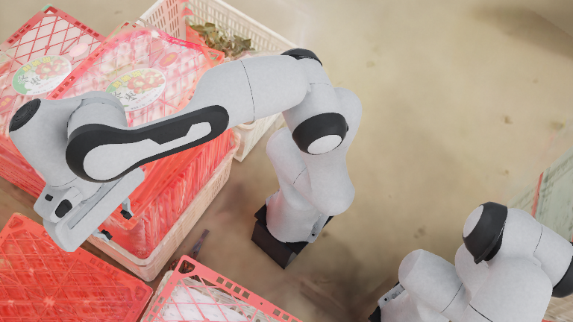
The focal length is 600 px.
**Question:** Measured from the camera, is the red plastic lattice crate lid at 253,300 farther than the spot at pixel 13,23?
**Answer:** No

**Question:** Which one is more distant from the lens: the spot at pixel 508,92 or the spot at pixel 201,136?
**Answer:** The spot at pixel 508,92.

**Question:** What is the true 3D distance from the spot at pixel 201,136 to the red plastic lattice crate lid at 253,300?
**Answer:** Around 0.51 m, point to point.

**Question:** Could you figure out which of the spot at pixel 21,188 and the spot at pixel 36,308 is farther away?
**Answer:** The spot at pixel 21,188, I'd say.

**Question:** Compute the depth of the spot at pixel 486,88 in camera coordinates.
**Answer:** Its depth is about 2.29 m.

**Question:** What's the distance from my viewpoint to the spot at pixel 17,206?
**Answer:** Looks like 1.83 m.

